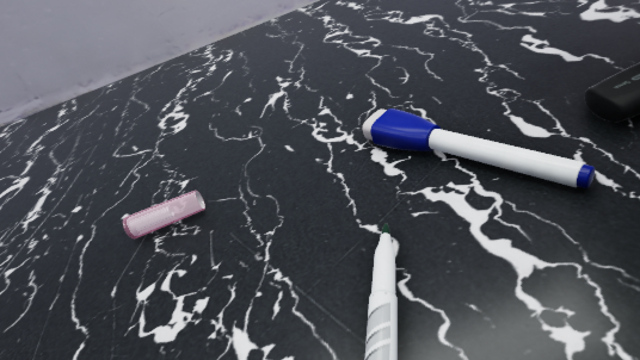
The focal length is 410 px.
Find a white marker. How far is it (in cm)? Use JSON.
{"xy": [477, 149], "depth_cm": 18.5}
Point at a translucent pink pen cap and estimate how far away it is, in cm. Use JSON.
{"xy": [139, 228], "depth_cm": 21.3}
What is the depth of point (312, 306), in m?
0.16
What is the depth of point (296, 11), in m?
0.47
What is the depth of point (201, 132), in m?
0.30
